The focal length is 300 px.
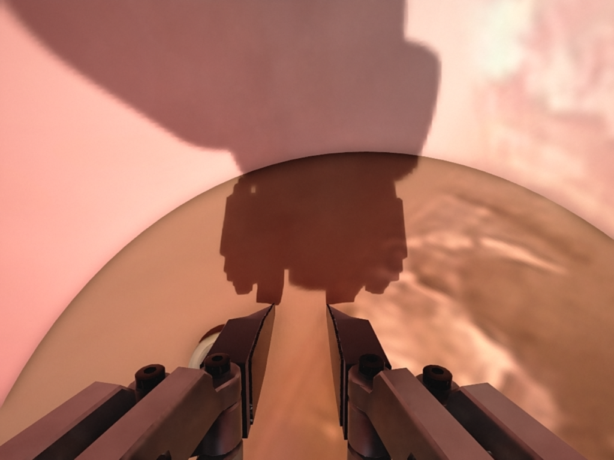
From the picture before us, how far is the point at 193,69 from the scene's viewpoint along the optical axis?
4.76 inches

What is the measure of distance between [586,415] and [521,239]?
7.7 cm

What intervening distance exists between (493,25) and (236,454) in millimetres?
166

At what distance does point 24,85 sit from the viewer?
0.323 ft

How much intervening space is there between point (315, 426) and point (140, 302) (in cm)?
9.5

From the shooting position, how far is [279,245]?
15.2cm

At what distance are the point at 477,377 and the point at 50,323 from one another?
0.627 feet

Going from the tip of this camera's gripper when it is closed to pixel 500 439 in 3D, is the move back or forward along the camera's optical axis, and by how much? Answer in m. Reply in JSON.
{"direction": "back", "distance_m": 0.091}

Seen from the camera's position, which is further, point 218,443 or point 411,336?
point 411,336

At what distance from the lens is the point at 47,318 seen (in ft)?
0.445

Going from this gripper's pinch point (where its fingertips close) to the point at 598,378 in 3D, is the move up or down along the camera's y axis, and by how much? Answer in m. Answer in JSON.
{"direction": "down", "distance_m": 0.029}

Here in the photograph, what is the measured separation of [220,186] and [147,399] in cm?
12.8

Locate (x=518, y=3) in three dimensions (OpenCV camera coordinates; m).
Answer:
(0.078, -0.084, 0.112)

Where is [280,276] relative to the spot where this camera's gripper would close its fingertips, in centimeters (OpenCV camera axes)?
(-1.0, -1.3, 1.2)

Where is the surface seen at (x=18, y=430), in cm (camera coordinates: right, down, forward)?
(-11.8, 8.2, 12.4)

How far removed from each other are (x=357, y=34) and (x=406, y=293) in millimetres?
116

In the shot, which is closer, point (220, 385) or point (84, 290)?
point (220, 385)

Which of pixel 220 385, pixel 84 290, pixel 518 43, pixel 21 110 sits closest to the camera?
pixel 220 385

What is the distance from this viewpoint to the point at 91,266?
0.144 m

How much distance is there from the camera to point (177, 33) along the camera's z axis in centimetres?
11.1

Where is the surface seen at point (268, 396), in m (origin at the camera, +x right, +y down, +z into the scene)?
(-0.016, 0.070, 0.128)

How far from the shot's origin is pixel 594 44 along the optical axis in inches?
4.48

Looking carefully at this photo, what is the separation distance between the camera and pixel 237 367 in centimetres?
6.9

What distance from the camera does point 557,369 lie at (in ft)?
0.432

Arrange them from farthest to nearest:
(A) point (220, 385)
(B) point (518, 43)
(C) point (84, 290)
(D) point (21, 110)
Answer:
(C) point (84, 290) > (B) point (518, 43) > (D) point (21, 110) > (A) point (220, 385)

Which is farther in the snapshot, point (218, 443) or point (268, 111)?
point (268, 111)

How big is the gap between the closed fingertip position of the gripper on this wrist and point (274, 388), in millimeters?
35
